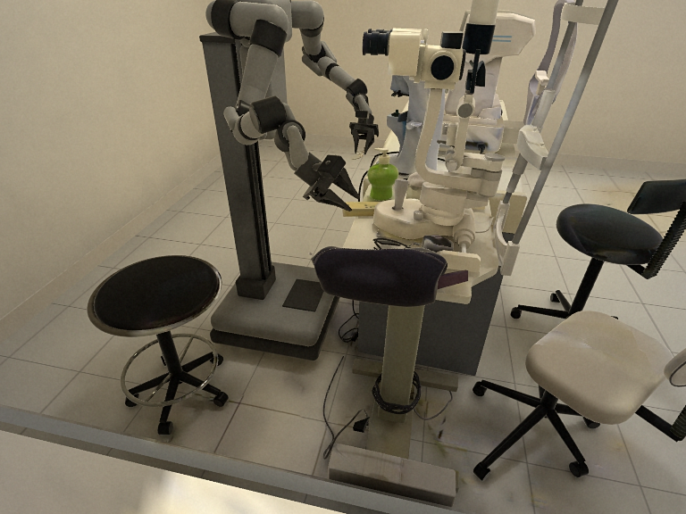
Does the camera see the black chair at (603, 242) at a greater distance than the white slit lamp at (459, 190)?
Yes

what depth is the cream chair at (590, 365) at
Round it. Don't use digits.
One hundred nineteen centimetres

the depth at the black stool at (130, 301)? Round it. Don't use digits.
One hundred twenty-eight centimetres

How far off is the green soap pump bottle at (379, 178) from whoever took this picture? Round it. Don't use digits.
One hundred fifteen centimetres

